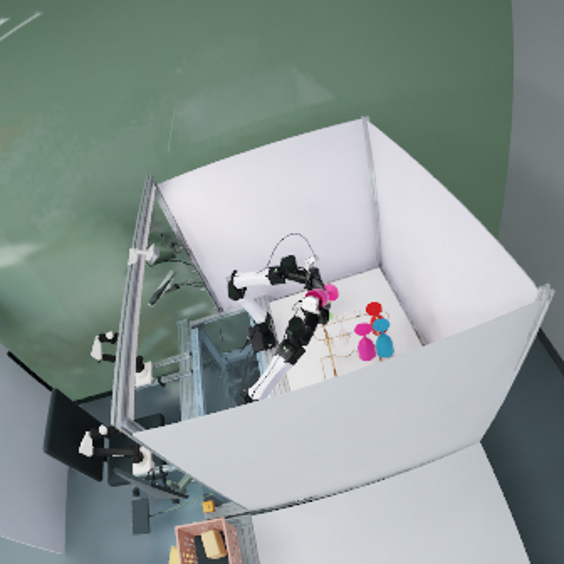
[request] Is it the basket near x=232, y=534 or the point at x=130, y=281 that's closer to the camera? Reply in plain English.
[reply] I'd say the point at x=130, y=281.
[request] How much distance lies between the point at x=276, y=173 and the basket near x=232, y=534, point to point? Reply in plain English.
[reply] Close to 5.4 feet.
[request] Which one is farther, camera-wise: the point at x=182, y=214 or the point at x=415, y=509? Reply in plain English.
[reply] The point at x=182, y=214 is further.
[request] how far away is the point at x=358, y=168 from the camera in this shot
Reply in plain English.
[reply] 6.1 feet or so.
